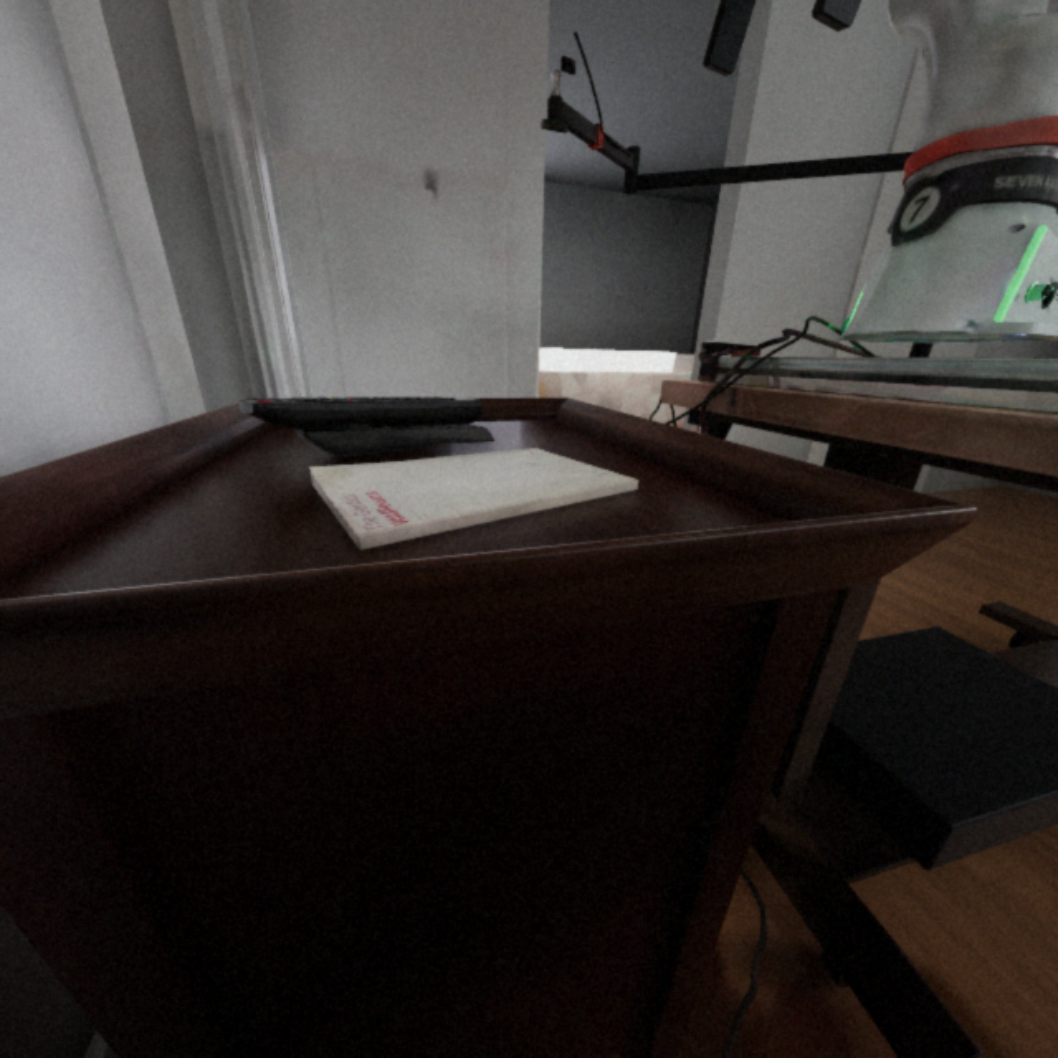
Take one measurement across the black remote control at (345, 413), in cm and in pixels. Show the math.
Physical size ≈ 20.0 cm
Endpoints: (247, 413), (481, 413)
Size in the image = 481 - 247 = 234 px
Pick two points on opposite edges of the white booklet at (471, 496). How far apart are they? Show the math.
Physical size ≈ 19.1 cm
Endpoints: (329, 508), (637, 483)
Size in the image = sqrt((637 - 329)^2 + (508 - 483)^2) = 309 px
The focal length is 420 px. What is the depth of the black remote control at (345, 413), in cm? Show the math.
Depth = focal length * physical size / size in the image = 420 * 20.0 / 234 = 35.9 cm
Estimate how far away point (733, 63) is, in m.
0.282
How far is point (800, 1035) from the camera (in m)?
0.504
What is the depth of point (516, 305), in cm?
154.9
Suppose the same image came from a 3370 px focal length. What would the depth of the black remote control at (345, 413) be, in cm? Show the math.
Depth = focal length * physical size / size in the image = 3370 * 20.0 / 234 = 288.0 cm
